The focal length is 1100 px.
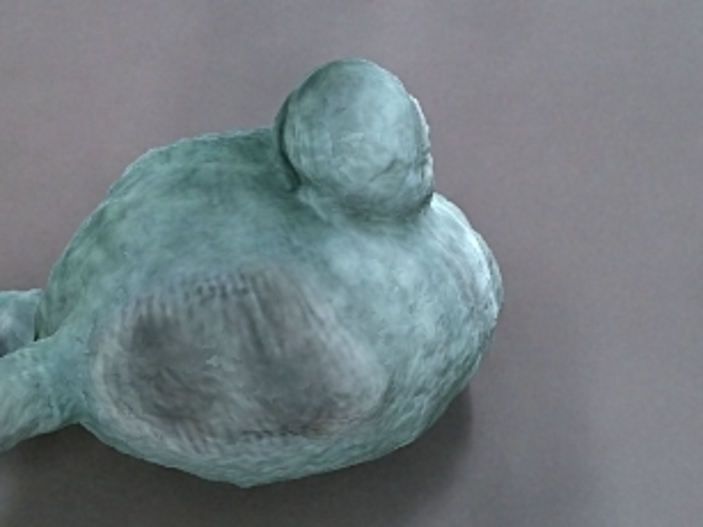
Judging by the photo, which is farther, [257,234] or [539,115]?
[539,115]

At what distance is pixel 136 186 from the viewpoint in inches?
8.51

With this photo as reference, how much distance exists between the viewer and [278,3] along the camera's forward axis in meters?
0.374

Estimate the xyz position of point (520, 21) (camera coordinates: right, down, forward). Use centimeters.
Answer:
(5.6, -8.0, 36.6)

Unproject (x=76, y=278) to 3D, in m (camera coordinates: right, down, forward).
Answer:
(-0.053, 0.003, 0.209)

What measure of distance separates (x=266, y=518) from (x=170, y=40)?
186 millimetres

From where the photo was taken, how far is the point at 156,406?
192mm

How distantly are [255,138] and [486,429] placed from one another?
0.079m

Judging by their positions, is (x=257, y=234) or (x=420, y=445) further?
(x=420, y=445)

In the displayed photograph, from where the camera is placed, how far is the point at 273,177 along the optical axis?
215 millimetres

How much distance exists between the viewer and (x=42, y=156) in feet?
1.012

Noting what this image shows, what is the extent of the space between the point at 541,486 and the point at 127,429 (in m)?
0.086

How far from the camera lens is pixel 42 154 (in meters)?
0.309

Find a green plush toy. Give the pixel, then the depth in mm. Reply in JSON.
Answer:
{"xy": [376, 285], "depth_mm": 199}

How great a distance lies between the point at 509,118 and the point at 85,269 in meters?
0.158

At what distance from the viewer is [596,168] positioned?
30.8 centimetres

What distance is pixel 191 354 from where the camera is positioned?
0.190 m
